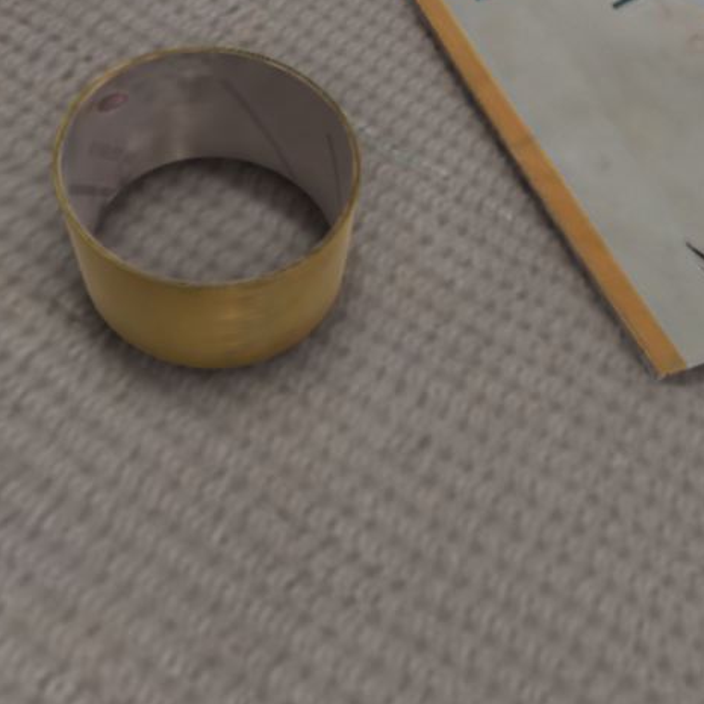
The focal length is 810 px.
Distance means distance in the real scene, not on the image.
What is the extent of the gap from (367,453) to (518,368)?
0.06 metres

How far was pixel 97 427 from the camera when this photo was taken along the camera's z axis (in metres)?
0.25

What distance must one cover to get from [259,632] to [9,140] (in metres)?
0.20

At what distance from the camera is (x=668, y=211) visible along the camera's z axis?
0.31 m

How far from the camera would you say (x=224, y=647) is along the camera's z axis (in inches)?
9.03

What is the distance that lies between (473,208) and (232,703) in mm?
190

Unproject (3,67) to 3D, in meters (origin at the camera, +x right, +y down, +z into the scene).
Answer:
(-0.133, -0.109, 0.308)

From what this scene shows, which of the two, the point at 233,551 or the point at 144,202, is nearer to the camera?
the point at 233,551

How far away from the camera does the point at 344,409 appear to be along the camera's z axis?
0.869 feet

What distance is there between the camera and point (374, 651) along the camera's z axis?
234 mm

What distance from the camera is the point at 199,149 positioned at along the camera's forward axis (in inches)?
11.63

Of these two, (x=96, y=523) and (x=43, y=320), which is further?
(x=43, y=320)

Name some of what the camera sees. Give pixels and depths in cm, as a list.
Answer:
- yellow tape roll (153, 117): 27.2 cm

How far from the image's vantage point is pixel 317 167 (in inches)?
11.06

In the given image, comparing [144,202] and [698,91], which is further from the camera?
[698,91]

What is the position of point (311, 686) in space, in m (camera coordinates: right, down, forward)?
(-0.011, 0.094, 0.228)

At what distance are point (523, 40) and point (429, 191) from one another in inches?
3.41

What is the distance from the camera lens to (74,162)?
24.6 centimetres
